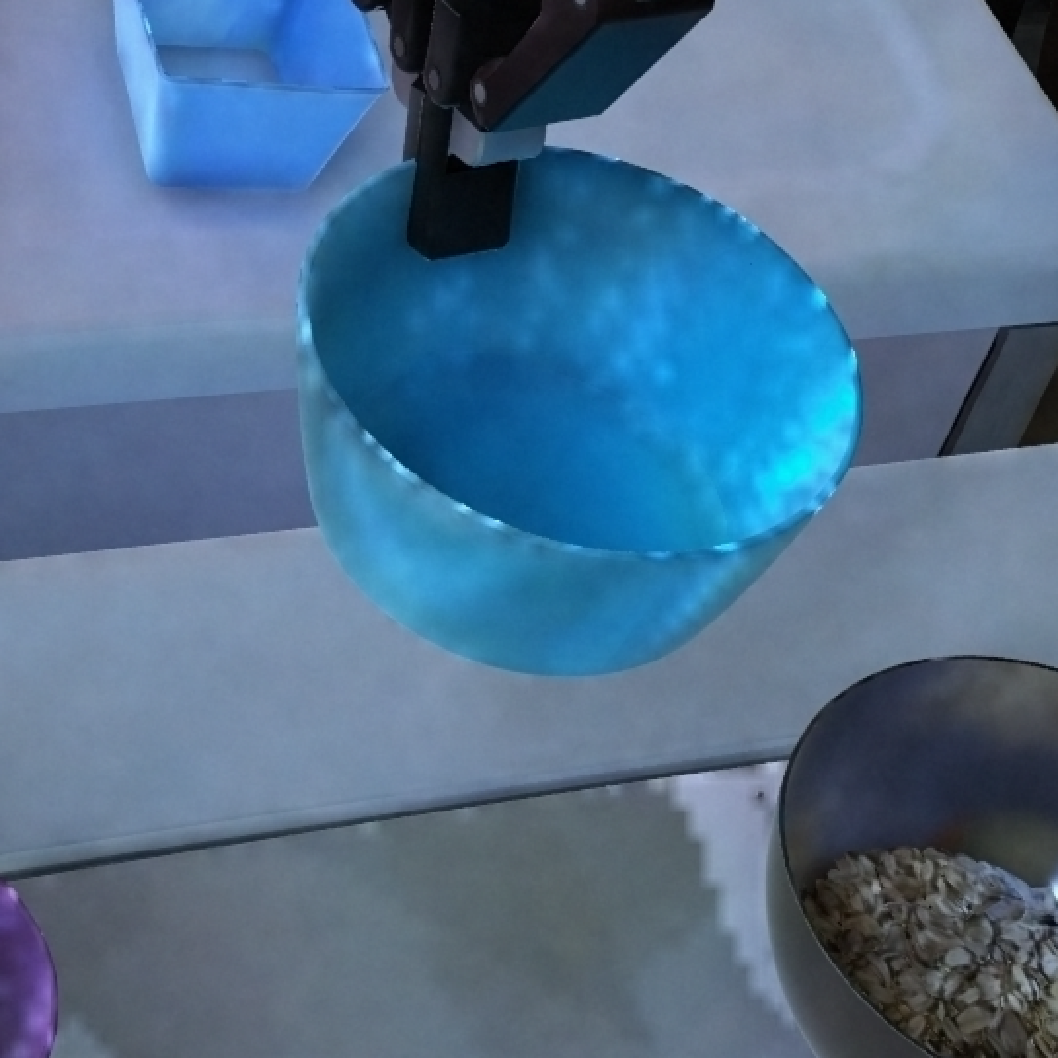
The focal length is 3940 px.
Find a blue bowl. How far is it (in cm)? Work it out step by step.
Location: (675, 421)
Opposite edges: (302, 435), (860, 385)
Size in pixels = √((860 - 302)² + (435 - 385)²) = 560 px
Actual size ≈ 11.7 cm
Depth = focal length · actual size / size in pixels = 3940 · 11.7 / 560 = 82.3 cm
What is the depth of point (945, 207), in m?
1.075
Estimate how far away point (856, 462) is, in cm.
110.8
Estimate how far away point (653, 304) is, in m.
0.851
